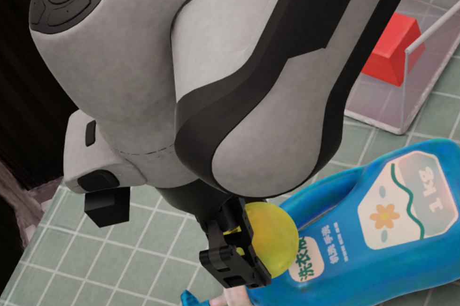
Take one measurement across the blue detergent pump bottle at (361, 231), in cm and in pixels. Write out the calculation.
Physical size ~ 12.8 cm
Endpoints: (341, 171), (386, 300)
Size in pixels = sqrt((386 - 341)**2 + (300 - 171)**2) = 137 px
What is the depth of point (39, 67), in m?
1.73
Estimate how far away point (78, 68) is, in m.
0.73
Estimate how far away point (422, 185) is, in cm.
100.6
